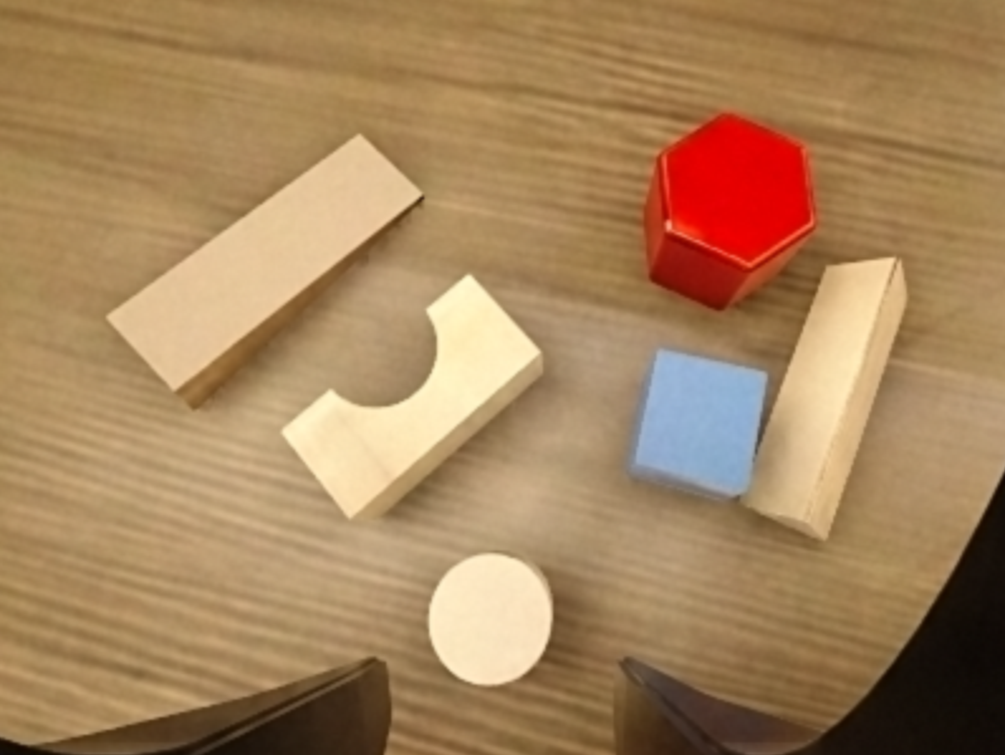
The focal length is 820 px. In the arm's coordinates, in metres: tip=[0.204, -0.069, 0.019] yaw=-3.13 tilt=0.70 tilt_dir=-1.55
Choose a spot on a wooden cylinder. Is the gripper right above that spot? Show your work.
Wooden cylinder: pixel (486, 599)
Where the gripper would land: (521, 629)
Gap right in the picture ≈ -0.009 m
Gap up in the picture ≈ 0.006 m
Picture right, in the arm's axes = (cos(yaw), sin(yaw)) = (cos(-3.13), sin(-3.13)) = (-1.000, -0.012)
Picture up, in the arm's axes = (-sin(yaw), cos(yaw)) = (0.012, -1.000)
Move = gap right × picture right + gap up × picture up = -0.009 × (-1.000, -0.012) + 0.006 × (0.012, -1.000) = (0.009, -0.006) m
Goal = tip + move = (0.204, -0.069) + (0.009, -0.006) = (0.213, -0.075) m
Distance to move = √(0.009² + (-0.006)²) = 0.011 m
Lined up (within 0.02 m)? 0.011 < 0.02, so yes
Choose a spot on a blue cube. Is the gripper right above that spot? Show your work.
Blue cube: pixel (688, 407)
Where the gripper would land: (521, 629)
Gap right in the picture ≈ 0.041 m
Gap up in the picture ≈ 0.051 m
Picture right, in the arm's axes = (cos(yaw), sin(yaw)) = (cos(-3.13), sin(-3.13)) = (-1.000, -0.012)
Picture up, in the arm's axes = (-sin(yaw), cos(yaw)) = (0.012, -1.000)
Move = gap right × picture right + gap up × picture up = 0.041 × (-1.000, -0.012) + 0.051 × (0.012, -1.000) = (-0.040, -0.051) m
Goal = tip + move = (0.204, -0.069) + (-0.040, -0.051) = (0.164, -0.120) m
Distance to move = √((-0.040)² + (-0.051)²) = 0.065 m
Lined up (within 0.02 m)? 0.065 ≥ 0.02, so no
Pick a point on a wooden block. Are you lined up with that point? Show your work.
Wooden block: pixel (465, 326)
Where the gripper would land: (521, 629)
Gap right in the picture ≈ -0.015 m
Gap up in the picture ≈ 0.072 m
Picture right, in the arm's axes = (cos(yaw), sin(yaw)) = (cos(-3.13), sin(-3.13)) = (-1.000, -0.012)
Picture up, in the arm's axes = (-sin(yaw), cos(yaw)) = (0.012, -1.000)
Move = gap right × picture right + gap up × picture up = -0.015 × (-1.000, -0.012) + 0.072 × (0.012, -1.000) = (0.016, -0.072) m
Goal = tip + move = (0.204, -0.069) + (0.016, -0.072) = (0.220, -0.141) m
Distance to move = √(0.016² + (-0.072)²) = 0.074 m
Lined up (within 0.02 m)? 0.074 ≥ 0.02, so no
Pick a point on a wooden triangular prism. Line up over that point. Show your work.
Wooden triangular prism: pixel (784, 481)
Where the gripper would land: (521, 629)
Gap right in the picture ≈ 0.067 m
Gap up in the picture ≈ 0.034 m
Picture right, in the arm's axes = (cos(yaw), sin(yaw)) = (cos(-3.13), sin(-3.13)) = (-1.000, -0.012)
Picture up, in the arm's axes = (-sin(yaw), cos(yaw)) = (0.012, -1.000)
Move = gap right × picture right + gap up × picture up = 0.067 × (-1.000, -0.012) + 0.034 × (0.012, -1.000) = (-0.067, -0.035) m
Goal = tip + move = (0.204, -0.069) + (-0.067, -0.035) = (0.137, -0.104) m
Distance to move = √((-0.067)² + (-0.035)²) = 0.076 m
Lined up already (within 0.02 m)? 0.076 ≥ 0.02, so no
